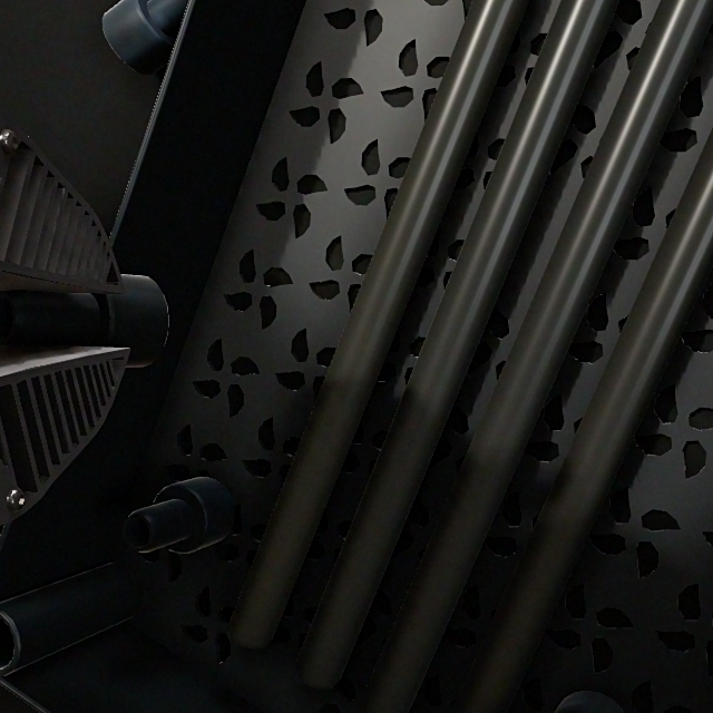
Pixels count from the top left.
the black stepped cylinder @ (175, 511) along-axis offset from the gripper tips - 2.4 in
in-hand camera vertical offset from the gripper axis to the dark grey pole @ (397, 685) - down 3.8 in
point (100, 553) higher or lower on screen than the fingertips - lower
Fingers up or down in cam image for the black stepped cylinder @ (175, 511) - down
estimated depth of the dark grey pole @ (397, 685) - 9.1 in
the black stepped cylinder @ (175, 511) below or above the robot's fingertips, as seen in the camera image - below
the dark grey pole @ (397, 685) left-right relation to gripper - right
